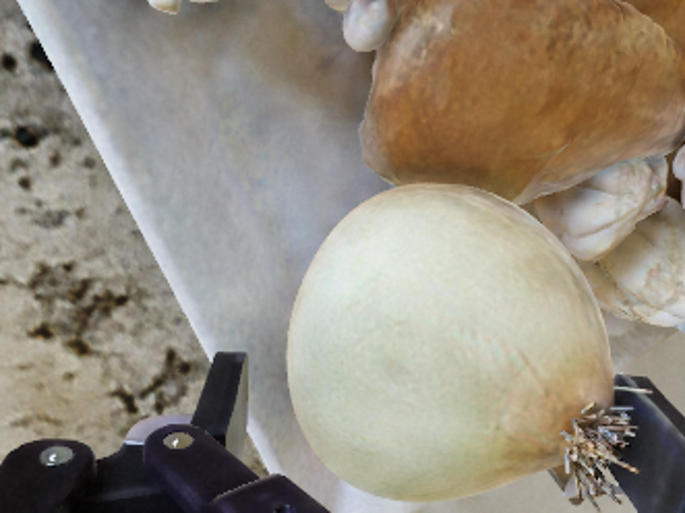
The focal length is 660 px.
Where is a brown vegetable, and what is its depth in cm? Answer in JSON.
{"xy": [539, 52], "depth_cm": 16.0}
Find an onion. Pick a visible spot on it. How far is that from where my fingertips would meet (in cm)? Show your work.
Where the fingertips would meet: at (419, 375), depth ≈ 17.2 cm
Onion: at (437, 329), depth ≈ 14.4 cm
Ahead = object depth − fingertip depth = 14.4 − 17.2 = -2.8 cm
Right of the fingertips ≈ 0.0 cm
Down from the fingertips ≈ -1.2 cm
Straight-line distance = √(ahead² + right² + down²) = √((-2.8)² + 0.0² + (-1.2)²) = 3.0 cm
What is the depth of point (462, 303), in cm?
14.4
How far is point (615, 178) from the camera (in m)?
0.20
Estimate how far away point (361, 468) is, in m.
0.17
